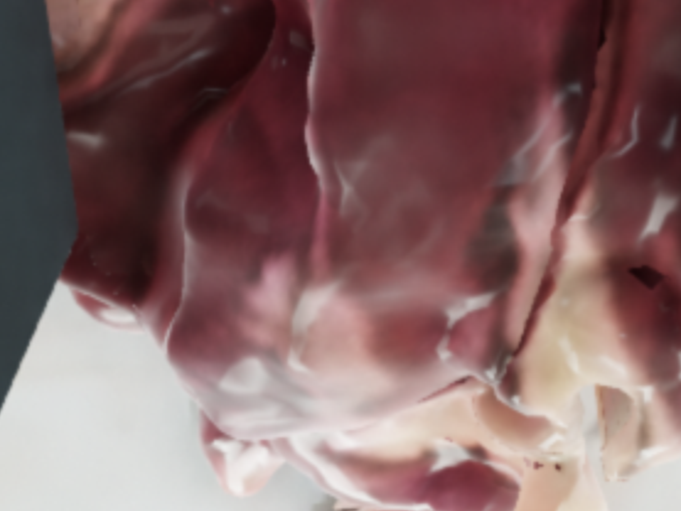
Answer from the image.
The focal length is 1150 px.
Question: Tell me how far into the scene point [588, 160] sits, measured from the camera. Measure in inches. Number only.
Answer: 3

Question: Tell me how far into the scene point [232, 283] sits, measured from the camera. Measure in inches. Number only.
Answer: 3

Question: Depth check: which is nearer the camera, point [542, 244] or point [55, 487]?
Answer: point [542, 244]

